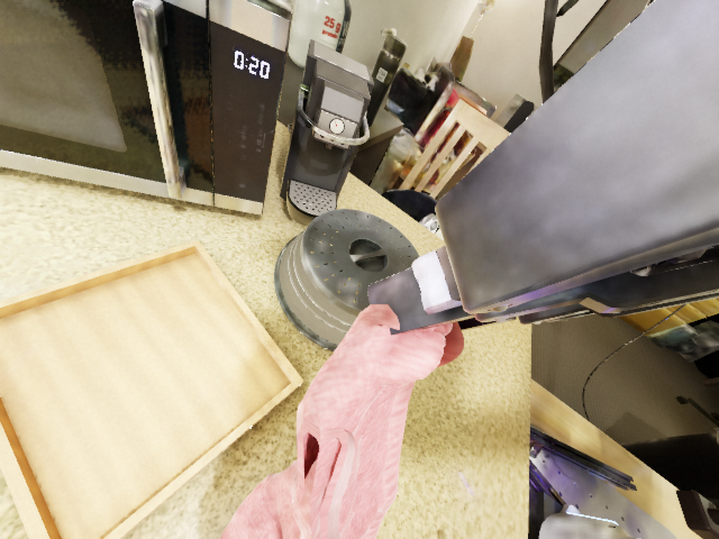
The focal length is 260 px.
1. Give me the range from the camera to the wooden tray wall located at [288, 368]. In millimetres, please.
325 mm.
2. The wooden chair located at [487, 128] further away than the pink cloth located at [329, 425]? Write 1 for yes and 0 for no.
1
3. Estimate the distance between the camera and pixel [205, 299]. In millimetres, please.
351 mm.
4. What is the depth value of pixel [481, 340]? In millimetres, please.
519 mm.
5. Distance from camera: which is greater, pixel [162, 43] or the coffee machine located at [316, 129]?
The coffee machine located at [316, 129].
